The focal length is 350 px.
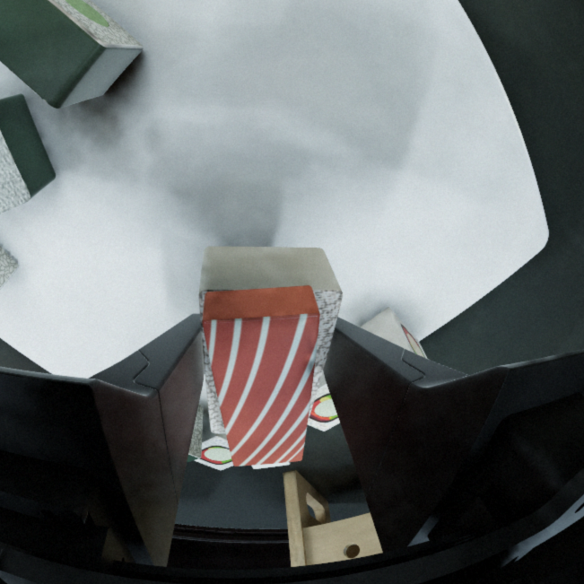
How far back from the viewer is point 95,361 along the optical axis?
0.547 ft

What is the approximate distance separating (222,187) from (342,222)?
4.9 centimetres

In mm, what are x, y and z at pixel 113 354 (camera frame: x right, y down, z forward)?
(-93, 35, 165)

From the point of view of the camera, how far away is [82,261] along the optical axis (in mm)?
129

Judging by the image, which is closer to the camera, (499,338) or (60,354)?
(60,354)

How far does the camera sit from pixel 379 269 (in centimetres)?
15.3

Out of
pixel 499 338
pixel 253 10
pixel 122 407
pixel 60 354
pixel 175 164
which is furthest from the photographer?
pixel 499 338

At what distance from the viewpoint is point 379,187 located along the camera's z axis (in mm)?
128

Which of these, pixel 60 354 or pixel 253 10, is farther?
pixel 60 354

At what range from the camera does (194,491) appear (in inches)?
12.09

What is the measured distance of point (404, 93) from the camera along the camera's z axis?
4.19 inches

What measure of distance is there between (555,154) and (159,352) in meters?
0.20

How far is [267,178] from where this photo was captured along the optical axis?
121 millimetres

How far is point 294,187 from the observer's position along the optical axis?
0.12 m

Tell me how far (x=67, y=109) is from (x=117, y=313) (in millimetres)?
94

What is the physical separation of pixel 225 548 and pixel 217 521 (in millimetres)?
73

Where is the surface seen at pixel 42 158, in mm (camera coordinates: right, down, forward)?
(-88, -47, 94)
